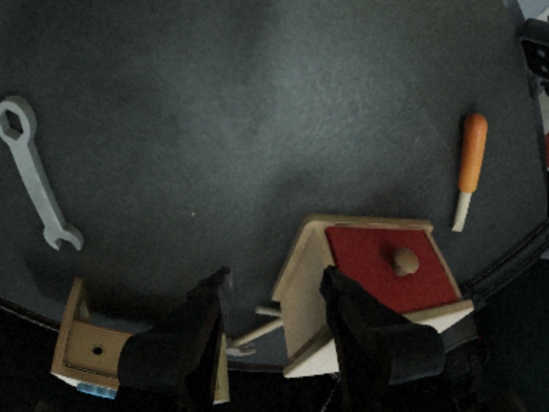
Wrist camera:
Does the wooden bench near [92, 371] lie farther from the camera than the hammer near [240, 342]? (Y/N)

N

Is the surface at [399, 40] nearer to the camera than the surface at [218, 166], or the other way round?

surface at [399, 40]

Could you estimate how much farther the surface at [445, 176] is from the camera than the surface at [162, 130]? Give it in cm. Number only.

6

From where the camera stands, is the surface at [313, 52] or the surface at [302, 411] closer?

surface at [313, 52]

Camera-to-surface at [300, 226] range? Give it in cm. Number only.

23

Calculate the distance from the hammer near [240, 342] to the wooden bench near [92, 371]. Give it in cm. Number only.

25

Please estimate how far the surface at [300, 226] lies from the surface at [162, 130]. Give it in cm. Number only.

14

